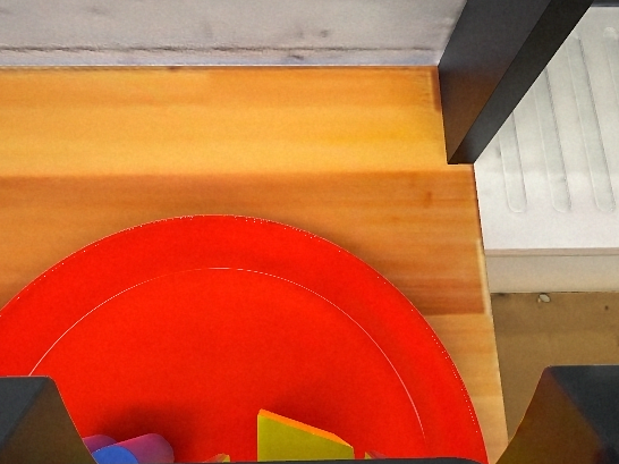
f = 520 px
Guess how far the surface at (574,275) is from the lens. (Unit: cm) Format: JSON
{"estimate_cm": 26.8}
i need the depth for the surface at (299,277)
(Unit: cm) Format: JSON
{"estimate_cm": 20.1}
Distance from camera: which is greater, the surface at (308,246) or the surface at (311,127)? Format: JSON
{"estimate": "surface at (311,127)"}
